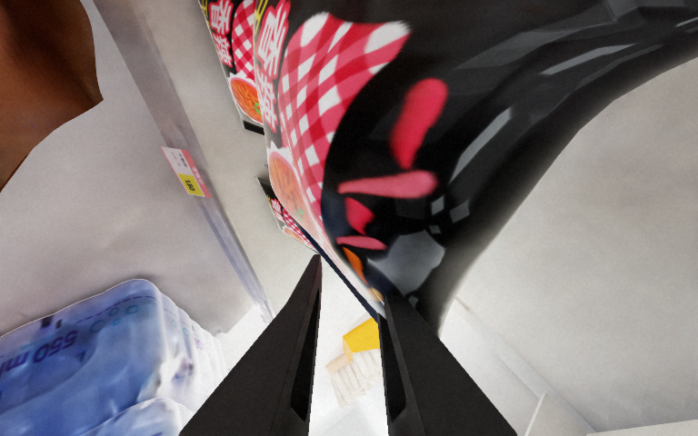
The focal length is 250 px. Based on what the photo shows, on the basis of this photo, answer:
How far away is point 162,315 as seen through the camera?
0.476 metres

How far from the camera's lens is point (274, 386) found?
0.061 meters

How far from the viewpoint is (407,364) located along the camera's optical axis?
0.066 m

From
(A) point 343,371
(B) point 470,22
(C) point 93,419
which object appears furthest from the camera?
(A) point 343,371

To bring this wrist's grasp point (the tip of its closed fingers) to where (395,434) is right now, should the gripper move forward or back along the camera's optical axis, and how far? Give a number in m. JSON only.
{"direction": "back", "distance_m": 0.038}

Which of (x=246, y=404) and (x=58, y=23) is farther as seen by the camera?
(x=58, y=23)

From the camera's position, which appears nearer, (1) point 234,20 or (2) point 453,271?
(2) point 453,271

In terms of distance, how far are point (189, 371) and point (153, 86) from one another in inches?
19.57

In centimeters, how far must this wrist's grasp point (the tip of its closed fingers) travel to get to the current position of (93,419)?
48.2

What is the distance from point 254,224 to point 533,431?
541 mm

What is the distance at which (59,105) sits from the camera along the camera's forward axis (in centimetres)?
12.0

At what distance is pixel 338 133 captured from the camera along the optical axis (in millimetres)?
62

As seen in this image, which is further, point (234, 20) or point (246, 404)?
point (234, 20)

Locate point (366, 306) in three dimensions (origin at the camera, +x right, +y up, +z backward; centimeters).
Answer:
(1.0, -4.9, -14.1)

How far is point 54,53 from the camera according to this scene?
0.119 m

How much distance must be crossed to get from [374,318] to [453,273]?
0.073 m

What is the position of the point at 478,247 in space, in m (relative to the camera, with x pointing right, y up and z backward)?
(0.034, -0.008, -0.067)

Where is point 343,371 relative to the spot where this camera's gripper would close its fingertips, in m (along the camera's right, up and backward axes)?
(-0.025, -0.631, -0.947)

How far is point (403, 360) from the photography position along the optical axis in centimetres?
6.9

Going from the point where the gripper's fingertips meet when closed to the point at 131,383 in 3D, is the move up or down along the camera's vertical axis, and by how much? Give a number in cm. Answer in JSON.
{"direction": "down", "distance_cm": 21.9}

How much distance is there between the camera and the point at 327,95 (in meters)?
0.063

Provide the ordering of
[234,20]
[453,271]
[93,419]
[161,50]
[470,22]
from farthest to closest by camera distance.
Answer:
[93,419] > [161,50] > [234,20] > [453,271] > [470,22]

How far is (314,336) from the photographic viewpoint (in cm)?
10.7

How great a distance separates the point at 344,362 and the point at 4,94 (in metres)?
1.201

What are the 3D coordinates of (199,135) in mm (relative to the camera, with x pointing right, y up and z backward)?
(-165, 91, -279)
